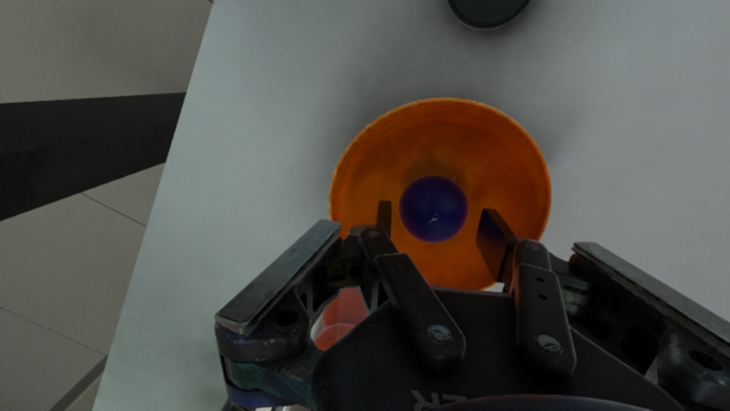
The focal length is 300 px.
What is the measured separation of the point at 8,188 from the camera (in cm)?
41.2

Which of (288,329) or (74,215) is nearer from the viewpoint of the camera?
(288,329)

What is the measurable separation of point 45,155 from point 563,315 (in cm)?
63.0

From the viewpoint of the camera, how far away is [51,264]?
1.239 metres

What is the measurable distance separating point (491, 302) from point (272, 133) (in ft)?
0.563

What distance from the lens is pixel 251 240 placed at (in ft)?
0.792

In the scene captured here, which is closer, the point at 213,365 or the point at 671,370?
the point at 671,370

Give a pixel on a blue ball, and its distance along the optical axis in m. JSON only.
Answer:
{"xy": [432, 199], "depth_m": 0.169}

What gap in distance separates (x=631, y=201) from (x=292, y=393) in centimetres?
23.7

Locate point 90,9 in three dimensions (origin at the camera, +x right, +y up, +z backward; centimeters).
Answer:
(-77.3, 55.3, -85.8)

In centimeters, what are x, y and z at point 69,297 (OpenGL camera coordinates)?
(-126.2, -39.2, -130.2)

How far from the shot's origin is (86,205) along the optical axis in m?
1.114

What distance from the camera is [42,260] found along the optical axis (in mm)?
1236

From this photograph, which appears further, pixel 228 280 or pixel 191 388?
pixel 191 388

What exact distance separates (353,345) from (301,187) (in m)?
0.158

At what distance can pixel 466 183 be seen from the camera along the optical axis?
199mm

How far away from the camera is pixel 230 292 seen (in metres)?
0.264

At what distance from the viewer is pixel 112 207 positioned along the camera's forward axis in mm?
1107
